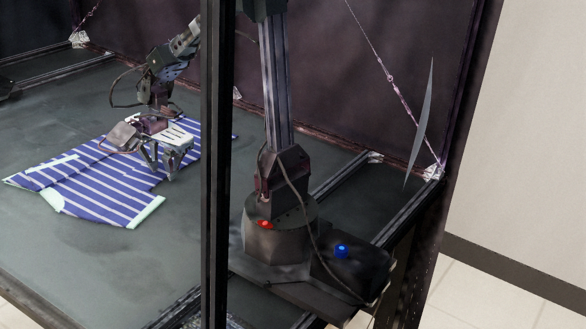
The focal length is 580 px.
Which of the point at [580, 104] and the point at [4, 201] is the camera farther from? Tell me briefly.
The point at [580, 104] is further away.

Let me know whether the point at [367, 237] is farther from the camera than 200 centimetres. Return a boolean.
false

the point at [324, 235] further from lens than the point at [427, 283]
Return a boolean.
false

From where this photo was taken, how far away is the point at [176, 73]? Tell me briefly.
Maybe 104.6 centimetres.

